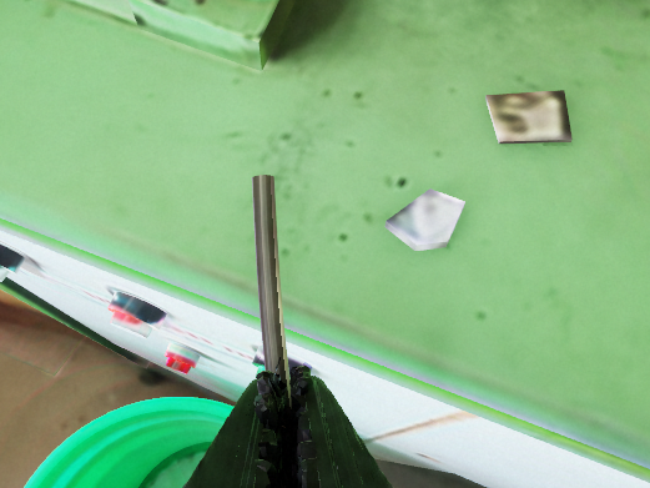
- the small white scrap at pixel [441, 216] distance from viewpoint: 175 millimeters
- the spot at [29, 151] depth from viewpoint: 182 millimeters
- farther one between the spot at [75, 423] and the spot at [313, 13]: the spot at [75, 423]
- lens-to-small rectangular plate at pixel [538, 126] distance: 184 millimeters
